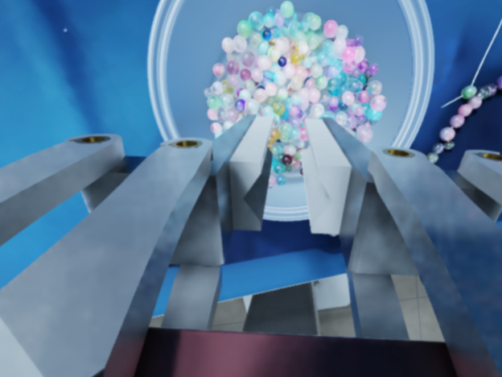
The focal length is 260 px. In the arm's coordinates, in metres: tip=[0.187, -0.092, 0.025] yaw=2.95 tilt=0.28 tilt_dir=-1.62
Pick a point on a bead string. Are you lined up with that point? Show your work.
Bead string: pixel (465, 109)
Where the gripper would land: (290, 143)
Gap right in the picture ≈ 0.117 m
Gap up in the picture ≈ 0.027 m
Picture right, in the arm's axes = (cos(yaw), sin(yaw)) = (cos(2.95), sin(2.95)) = (-0.982, 0.190)
Picture up, in the arm's axes = (-sin(yaw), cos(yaw)) = (-0.190, -0.982)
Move = gap right · picture right + gap up · picture up = 0.117 · (-0.982, 0.190) + 0.027 · (-0.190, -0.982) = (-0.120, -0.004) m
New position = tip + move = (0.187, -0.092) + (-0.120, -0.004) = (0.067, -0.096) m
Length of the move = √((-0.120)² + (-0.004)²) = 0.120 m
Lined up (within 0.02 m)? 0.120 ≥ 0.02, so no
